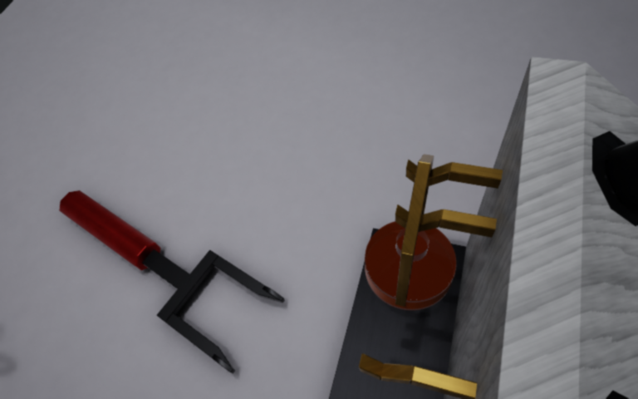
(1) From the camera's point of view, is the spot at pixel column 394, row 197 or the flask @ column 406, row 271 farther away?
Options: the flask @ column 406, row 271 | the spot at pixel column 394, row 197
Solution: the spot at pixel column 394, row 197
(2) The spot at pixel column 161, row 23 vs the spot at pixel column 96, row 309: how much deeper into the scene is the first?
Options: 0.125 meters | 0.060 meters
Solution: 0.125 meters
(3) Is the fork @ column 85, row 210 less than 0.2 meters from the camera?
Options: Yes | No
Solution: No
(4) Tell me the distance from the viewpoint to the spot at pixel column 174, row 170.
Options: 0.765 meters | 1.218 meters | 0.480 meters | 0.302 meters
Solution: 0.302 meters
